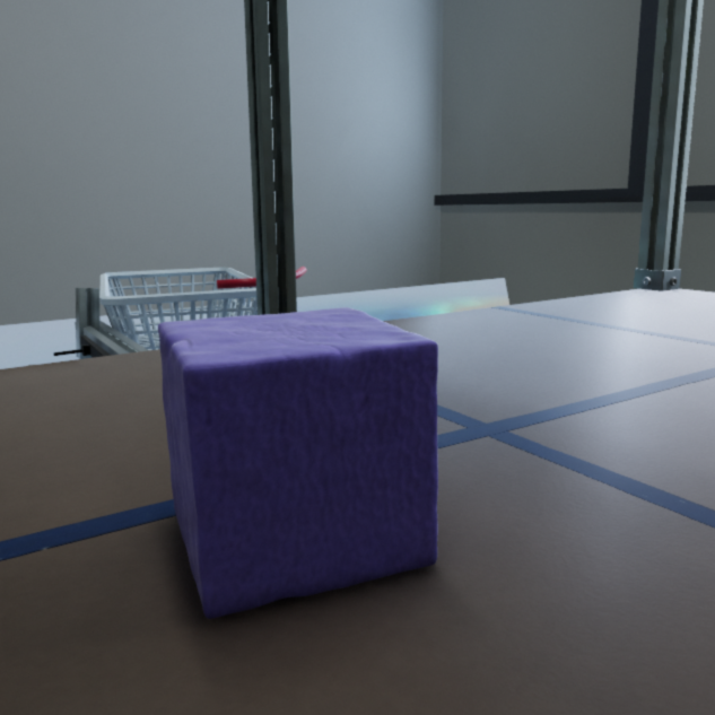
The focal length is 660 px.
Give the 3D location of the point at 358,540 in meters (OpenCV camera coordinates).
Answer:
(0.000, 0.045, 0.161)

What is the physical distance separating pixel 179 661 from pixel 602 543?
0.12 m

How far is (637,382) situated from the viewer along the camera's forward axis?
34.4 centimetres

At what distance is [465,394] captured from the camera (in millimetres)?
327

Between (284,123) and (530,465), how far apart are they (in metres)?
0.34

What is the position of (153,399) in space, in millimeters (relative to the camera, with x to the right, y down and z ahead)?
(-102, 21, 328)

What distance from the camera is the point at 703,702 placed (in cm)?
12.4

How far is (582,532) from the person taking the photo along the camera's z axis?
0.19 meters

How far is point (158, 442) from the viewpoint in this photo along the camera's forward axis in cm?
26.7

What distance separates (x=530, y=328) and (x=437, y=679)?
395 millimetres

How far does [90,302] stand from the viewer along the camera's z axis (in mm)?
665

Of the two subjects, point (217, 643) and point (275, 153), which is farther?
point (275, 153)

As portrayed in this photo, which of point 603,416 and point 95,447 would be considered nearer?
point 95,447

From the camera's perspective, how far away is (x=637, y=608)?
15.3 cm

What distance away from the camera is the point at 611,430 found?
27.2 cm

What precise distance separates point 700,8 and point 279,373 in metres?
0.70

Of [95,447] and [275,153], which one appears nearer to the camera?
[95,447]

